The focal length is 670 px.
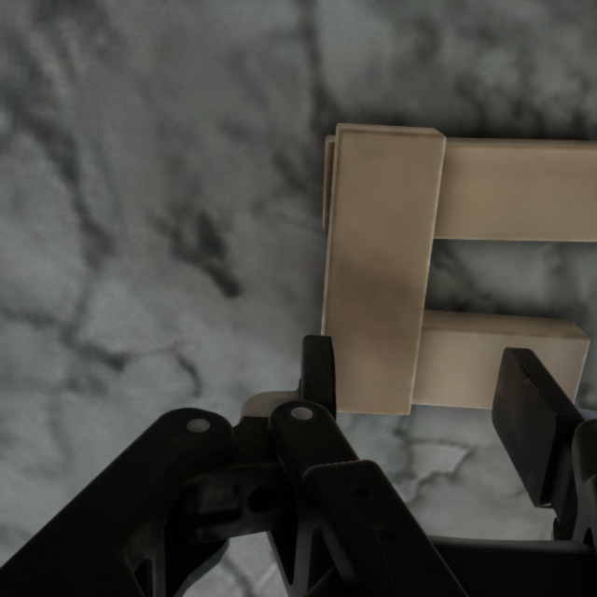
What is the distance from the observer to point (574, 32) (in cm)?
17.5

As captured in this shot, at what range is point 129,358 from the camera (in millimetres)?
209

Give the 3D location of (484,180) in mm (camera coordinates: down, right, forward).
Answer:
(-31, 48, 174)

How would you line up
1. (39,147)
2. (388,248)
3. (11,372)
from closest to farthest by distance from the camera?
(388,248) < (39,147) < (11,372)

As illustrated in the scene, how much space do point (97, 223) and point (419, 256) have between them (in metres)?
0.093

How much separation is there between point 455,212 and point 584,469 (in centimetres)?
8.3

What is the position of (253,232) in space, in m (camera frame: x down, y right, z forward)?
(-0.019, -0.013, 0.195)

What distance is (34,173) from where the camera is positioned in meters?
0.188

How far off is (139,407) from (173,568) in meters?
0.106

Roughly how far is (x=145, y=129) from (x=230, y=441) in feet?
0.339

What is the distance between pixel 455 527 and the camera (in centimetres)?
23.3

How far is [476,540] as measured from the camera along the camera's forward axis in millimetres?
98

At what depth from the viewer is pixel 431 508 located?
23.0 cm

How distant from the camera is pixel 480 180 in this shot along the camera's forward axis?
174 millimetres

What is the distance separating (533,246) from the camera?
7.73 inches

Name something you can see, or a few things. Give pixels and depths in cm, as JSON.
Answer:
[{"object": "wooden block", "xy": [388, 222], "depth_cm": 16.2}]

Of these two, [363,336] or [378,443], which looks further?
[378,443]

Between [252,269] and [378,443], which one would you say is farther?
[378,443]
